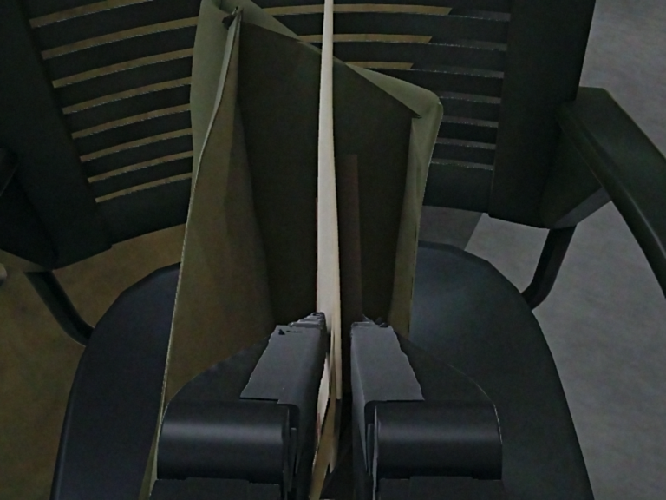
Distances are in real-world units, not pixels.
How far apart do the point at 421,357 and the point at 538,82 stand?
1.463 ft

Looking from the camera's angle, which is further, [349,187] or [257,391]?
[349,187]

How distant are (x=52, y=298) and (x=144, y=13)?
309 mm

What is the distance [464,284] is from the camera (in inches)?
27.38

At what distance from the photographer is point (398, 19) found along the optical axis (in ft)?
1.65

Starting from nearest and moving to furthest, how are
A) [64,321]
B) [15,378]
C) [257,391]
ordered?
[257,391]
[64,321]
[15,378]

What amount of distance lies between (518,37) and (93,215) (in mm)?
404

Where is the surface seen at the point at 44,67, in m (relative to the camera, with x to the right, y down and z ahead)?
(-0.215, -0.136, 0.486)

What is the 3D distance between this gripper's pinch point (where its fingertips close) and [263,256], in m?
0.23

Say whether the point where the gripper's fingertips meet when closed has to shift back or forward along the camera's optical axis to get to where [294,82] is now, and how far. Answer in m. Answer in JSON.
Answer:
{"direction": "forward", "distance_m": 0.116}

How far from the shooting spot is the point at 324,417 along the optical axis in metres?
0.15

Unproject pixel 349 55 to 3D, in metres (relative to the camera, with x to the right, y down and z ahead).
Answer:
(0.014, -0.159, 0.534)

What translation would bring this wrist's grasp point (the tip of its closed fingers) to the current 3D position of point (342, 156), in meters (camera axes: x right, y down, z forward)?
(0.001, -0.046, 0.008)

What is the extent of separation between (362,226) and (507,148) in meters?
0.26

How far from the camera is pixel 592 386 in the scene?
49.33 inches

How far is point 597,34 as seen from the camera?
1881 millimetres

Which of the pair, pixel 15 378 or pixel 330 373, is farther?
pixel 15 378

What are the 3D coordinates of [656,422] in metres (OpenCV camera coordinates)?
(0.600, 0.320, 1.208)

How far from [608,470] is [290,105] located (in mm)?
1100

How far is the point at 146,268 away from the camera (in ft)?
2.97

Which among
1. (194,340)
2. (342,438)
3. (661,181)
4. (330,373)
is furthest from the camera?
(661,181)

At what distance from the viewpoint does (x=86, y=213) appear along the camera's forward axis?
0.60 meters

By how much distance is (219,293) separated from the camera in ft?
0.91

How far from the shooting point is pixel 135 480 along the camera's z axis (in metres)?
0.60

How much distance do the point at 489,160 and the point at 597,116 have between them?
119mm

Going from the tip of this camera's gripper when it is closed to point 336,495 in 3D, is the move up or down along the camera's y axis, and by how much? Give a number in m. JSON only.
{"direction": "down", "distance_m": 0.051}

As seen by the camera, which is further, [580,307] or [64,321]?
[580,307]
